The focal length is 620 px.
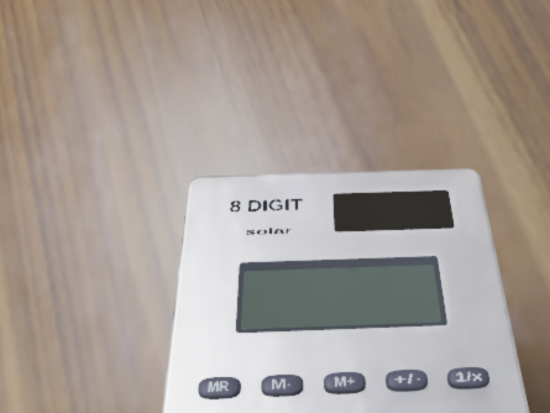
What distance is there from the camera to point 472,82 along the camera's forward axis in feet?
0.677

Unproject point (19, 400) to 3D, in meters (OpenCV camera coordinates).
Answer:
(-0.082, 0.063, 0.209)

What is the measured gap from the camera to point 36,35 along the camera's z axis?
26.4 cm

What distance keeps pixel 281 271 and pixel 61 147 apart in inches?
6.32

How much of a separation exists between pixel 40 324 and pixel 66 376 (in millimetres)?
21

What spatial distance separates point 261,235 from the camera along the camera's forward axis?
110mm

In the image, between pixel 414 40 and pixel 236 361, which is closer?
pixel 236 361

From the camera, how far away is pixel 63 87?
0.822 feet

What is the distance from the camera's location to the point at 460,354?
0.308 ft

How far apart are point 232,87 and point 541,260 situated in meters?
0.124

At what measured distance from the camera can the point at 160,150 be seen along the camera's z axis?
0.751ft

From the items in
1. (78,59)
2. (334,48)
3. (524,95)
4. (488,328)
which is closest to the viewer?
(488,328)

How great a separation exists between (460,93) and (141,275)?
0.124 meters

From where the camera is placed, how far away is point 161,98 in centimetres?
23.7

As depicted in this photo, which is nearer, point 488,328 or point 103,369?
point 488,328

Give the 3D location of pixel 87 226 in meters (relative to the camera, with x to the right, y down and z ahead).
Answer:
(-0.065, 0.007, 0.226)

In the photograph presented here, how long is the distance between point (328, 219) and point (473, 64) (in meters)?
0.125

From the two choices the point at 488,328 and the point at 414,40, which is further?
the point at 414,40

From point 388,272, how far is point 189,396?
38 millimetres

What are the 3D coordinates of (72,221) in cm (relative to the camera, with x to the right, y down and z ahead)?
(-7.1, 0.6, 22.8)

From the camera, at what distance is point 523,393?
89 mm

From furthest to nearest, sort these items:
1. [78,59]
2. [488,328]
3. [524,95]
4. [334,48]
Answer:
[78,59] → [334,48] → [524,95] → [488,328]

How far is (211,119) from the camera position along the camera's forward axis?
22.8 cm
